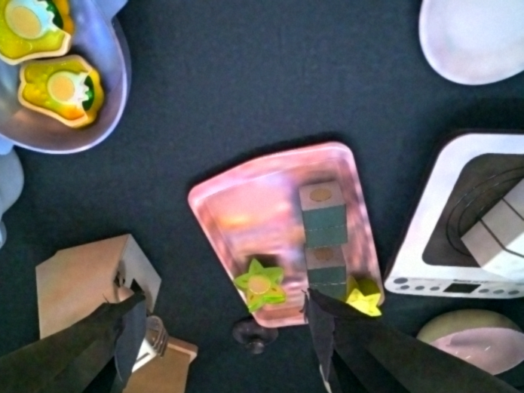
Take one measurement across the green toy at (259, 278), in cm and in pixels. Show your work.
Physical span ~ 5.0 cm
Endpoints: (253, 258), (267, 303)
Span in pixels = sqrt((267 - 253)**2 + (303 - 258)**2) = 47 px
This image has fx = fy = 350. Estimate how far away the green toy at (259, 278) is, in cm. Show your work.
Distance from the camera = focal length * physical span / span in pixels = 350 * 5.0 / 47 = 37.2 cm
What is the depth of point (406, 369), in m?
0.069
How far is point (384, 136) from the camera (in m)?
0.283
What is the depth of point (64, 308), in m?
0.294
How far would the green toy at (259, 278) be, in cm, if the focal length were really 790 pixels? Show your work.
Distance from the camera = focal length * physical span / span in pixels = 790 * 5.0 / 47 = 84.0 cm
